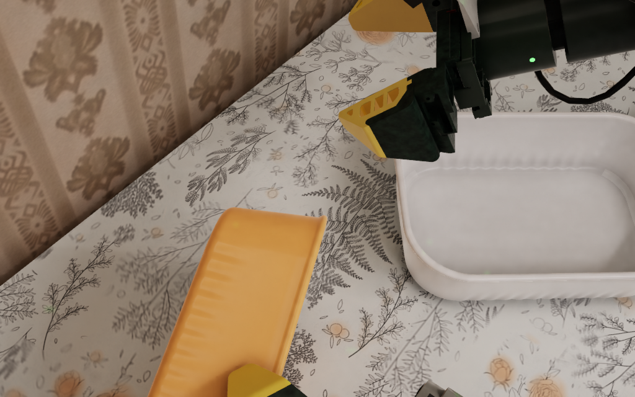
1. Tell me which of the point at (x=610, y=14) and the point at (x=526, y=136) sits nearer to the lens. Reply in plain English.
The point at (x=610, y=14) is the nearer one.
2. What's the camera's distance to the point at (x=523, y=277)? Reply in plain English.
It's roughly 562 millimetres from the lens.
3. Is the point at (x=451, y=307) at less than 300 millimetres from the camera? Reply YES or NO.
NO.
